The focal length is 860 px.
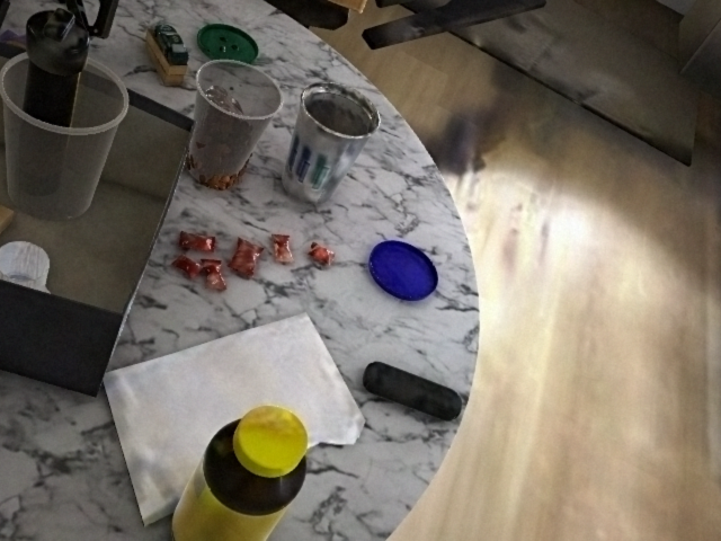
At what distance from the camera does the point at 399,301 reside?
3.268 ft

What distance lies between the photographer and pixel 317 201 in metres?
1.042

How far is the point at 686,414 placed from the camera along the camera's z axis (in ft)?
7.177

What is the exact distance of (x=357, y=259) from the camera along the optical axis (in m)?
1.015

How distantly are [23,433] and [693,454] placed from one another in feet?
5.847

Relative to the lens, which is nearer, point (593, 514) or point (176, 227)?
point (176, 227)

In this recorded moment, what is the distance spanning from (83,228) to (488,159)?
186.0 cm

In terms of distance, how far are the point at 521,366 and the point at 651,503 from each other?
0.418 meters

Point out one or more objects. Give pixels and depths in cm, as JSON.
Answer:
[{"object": "green lid", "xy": [248, 53], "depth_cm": 119.8}, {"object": "black rounded slab", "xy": [399, 386], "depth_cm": 88.9}, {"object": "steel tumbler", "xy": [323, 118], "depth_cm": 104.1}, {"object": "clear tub", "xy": [53, 159], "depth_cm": 80.8}]

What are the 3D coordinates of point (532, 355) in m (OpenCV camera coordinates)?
(0.421, 0.208, 2.120)

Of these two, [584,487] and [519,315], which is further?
[519,315]

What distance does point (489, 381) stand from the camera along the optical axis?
6.597 feet

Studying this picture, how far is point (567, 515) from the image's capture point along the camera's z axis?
184.1 cm

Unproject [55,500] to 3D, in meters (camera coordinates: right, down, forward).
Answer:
(-0.249, 0.188, 0.702)

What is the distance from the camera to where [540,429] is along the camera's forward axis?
6.467 ft

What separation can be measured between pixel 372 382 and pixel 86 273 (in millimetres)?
307

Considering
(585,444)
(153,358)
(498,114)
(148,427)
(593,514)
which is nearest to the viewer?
(148,427)

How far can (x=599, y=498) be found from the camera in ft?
6.248
